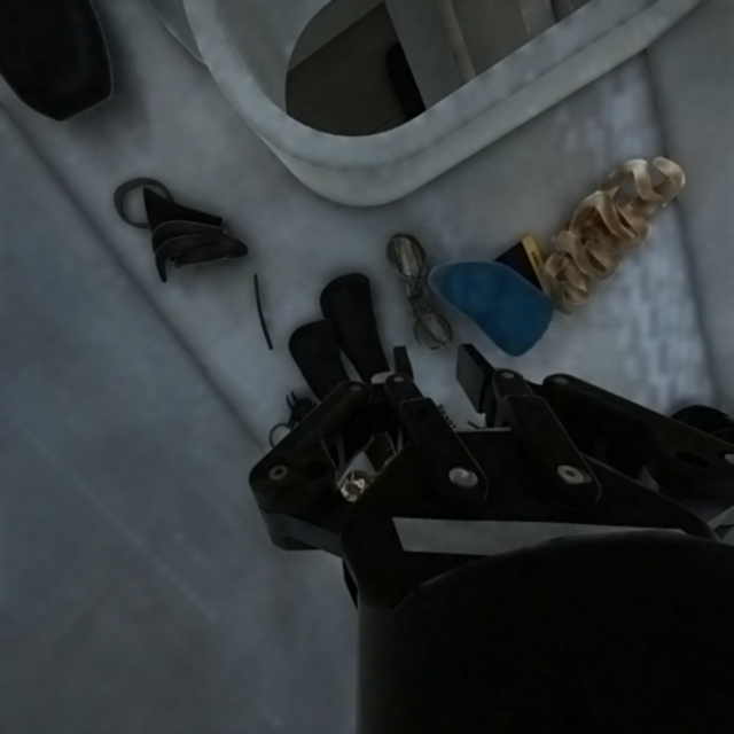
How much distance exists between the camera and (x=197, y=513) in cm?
16.3

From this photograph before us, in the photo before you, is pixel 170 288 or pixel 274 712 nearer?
pixel 274 712

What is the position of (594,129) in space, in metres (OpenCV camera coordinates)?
(0.127, -0.133, 0.163)

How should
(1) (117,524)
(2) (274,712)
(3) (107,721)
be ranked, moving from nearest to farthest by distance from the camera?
(3) (107,721), (1) (117,524), (2) (274,712)

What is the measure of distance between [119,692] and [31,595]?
0.155 ft

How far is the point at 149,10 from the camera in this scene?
15.5 centimetres

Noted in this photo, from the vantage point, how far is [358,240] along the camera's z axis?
186 millimetres

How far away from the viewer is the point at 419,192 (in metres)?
0.176

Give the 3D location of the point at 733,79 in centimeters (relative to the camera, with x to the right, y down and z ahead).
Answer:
(16.0, -12.5, 12.8)

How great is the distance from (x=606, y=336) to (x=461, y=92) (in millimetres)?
178

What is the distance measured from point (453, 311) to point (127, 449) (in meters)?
0.201

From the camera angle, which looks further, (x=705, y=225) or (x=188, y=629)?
(x=705, y=225)

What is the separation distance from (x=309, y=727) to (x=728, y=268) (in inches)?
13.74

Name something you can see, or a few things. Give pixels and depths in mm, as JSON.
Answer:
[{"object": "translucent grey hair clip", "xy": [404, 243], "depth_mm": 182}, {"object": "black hair clip", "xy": [157, 217], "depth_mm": 177}, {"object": "wide black comb", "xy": [349, 318], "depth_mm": 197}, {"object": "dark grey hair tie", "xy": [120, 195], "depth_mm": 181}]

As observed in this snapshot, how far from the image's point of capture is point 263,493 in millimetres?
75

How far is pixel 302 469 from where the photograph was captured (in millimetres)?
78

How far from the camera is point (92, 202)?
18.5 cm

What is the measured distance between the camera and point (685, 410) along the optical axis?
0.204 m
